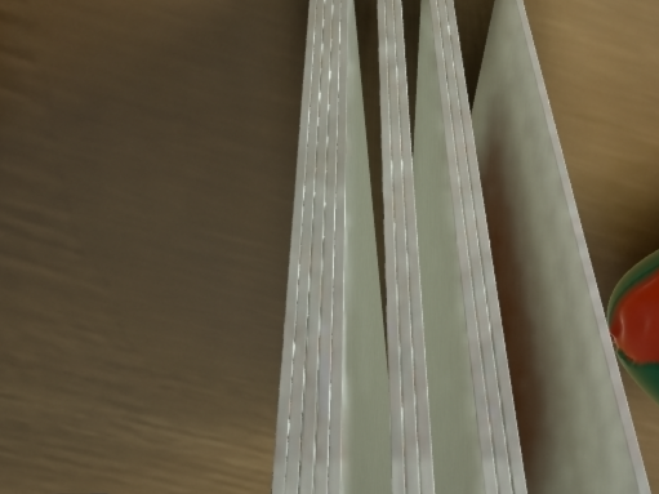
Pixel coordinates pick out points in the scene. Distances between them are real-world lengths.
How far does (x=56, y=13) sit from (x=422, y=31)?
53 mm

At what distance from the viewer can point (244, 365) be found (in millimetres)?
206

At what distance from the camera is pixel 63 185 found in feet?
0.593

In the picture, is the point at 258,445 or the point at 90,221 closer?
the point at 90,221

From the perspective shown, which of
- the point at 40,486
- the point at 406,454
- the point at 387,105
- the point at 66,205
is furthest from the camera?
the point at 40,486

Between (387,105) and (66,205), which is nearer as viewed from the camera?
(387,105)

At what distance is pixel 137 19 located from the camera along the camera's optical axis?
0.162m

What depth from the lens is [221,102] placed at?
17.0 cm

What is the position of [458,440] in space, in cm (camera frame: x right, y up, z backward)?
(1.2, -1.7, -9.9)

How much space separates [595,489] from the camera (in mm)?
90

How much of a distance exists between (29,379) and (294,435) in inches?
5.34

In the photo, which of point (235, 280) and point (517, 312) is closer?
point (517, 312)

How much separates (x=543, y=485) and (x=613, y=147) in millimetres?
81

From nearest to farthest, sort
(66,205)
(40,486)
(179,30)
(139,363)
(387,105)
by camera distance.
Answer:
(387,105) < (179,30) < (66,205) < (139,363) < (40,486)

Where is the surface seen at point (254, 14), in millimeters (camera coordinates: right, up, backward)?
(-11, 34, -161)

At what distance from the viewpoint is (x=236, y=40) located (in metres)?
0.164

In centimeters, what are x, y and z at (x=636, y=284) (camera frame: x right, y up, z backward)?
(4.7, -0.6, -16.8)

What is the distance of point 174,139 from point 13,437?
7.9cm

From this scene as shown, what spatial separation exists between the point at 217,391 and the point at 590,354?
12.4 centimetres

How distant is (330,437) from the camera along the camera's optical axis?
84mm

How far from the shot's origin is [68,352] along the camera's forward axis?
0.204 metres

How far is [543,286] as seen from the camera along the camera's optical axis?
11.4 cm
